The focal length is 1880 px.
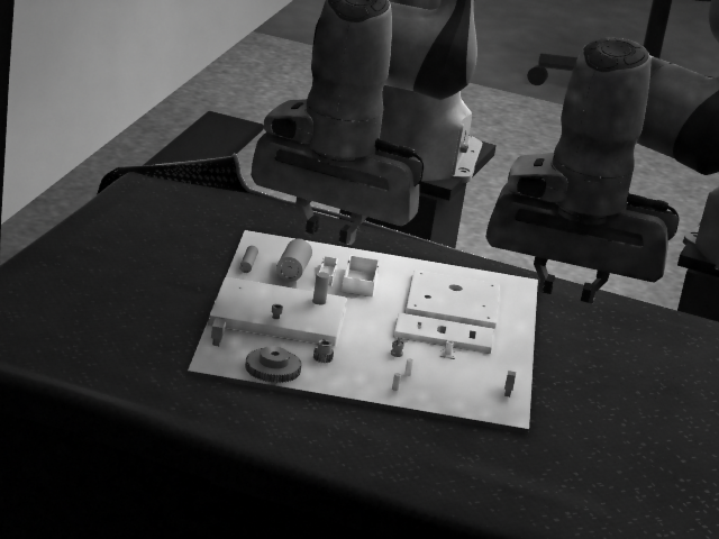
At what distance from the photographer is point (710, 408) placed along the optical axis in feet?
7.151

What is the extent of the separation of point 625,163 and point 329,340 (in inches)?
16.16

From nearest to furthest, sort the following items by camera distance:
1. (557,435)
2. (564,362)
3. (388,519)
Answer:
1. (388,519)
2. (557,435)
3. (564,362)

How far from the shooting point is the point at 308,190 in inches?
86.11

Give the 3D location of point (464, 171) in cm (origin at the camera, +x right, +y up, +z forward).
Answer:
(15.0, 14.0, 268.1)

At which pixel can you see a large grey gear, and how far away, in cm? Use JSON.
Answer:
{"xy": [261, 363], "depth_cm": 210.0}

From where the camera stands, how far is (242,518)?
6.493ft

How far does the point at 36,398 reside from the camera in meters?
2.023

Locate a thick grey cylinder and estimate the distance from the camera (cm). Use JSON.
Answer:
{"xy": [290, 258], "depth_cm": 230.1}

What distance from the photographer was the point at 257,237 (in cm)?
241.5

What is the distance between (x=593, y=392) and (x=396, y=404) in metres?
0.253

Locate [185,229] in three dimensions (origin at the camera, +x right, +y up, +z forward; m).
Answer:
(-0.224, 0.051, 2.426)

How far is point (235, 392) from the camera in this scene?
2069mm

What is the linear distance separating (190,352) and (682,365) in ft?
1.960

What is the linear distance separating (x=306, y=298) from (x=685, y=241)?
60.5cm

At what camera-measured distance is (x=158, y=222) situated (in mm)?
2433

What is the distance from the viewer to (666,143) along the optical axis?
2.027 metres

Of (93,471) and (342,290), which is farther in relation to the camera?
(342,290)

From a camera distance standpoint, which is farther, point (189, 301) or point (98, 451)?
point (189, 301)
